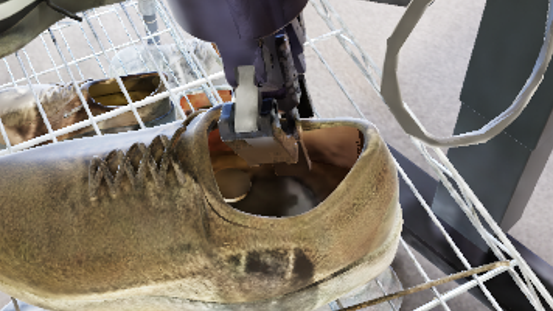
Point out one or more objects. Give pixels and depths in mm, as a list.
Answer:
- brown shoe (134,227): 468 mm

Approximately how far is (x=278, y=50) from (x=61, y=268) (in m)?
0.181

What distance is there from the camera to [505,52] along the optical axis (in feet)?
2.431

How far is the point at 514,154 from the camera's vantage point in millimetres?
824

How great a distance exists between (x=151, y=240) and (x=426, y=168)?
2.862 ft

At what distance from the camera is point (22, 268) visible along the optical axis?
1.577ft

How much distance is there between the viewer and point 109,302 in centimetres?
49.0

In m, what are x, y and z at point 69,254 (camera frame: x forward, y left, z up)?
(0.473, 0.119, -0.057)

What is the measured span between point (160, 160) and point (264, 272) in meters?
0.087

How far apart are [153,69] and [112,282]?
87.7cm

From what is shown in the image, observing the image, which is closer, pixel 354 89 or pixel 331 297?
pixel 331 297

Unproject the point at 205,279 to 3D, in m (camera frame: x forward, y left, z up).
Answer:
(0.466, 0.040, -0.071)

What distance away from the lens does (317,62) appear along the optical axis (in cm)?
141.6

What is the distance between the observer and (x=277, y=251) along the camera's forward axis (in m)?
0.457

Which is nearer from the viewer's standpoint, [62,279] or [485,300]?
[62,279]

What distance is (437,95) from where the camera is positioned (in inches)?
53.97

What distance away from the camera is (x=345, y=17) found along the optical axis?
148.2cm

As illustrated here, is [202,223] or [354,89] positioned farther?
[354,89]
